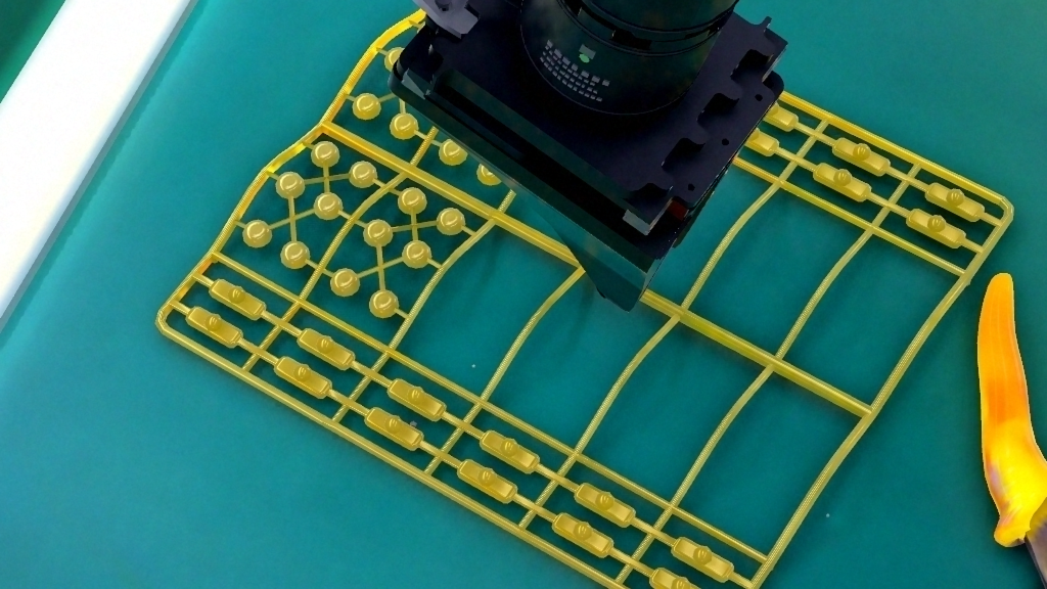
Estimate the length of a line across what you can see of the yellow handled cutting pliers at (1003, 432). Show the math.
True size: about 1.7 cm
Edges: (981, 435), (1032, 429)
Apparent size = sqrt((1032 - 981)^2 + (435 - 429)^2) = 51 px
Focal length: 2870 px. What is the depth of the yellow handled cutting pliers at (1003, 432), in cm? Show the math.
Depth = focal length * true size / apparent size = 2870 * 1.7 / 51 = 95.7 cm
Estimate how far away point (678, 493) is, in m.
0.924
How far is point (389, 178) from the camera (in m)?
1.002
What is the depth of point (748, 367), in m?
0.956
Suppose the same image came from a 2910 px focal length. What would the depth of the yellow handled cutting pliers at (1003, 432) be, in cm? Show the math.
Depth = focal length * true size / apparent size = 2910 * 1.7 / 51 = 97.0 cm
